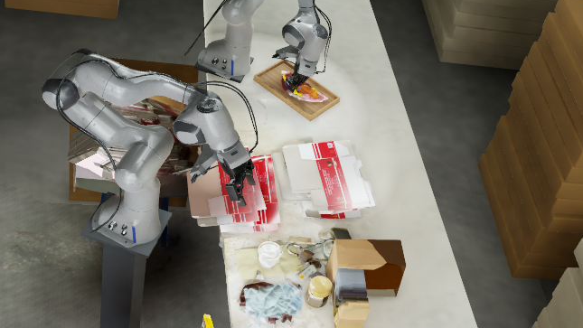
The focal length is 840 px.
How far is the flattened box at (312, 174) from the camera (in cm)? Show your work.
Actual size ≈ 24.7 cm
Edges: (289, 177), (354, 170)
Apparent size = √((354 − 289)² + (177 − 170)²) = 65 px
Depth = focal length × actual size / apparent size = 840 × 24.7 / 65 = 319.2 cm
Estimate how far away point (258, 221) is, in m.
2.94
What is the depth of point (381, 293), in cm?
281.3
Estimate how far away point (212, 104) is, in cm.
232.5
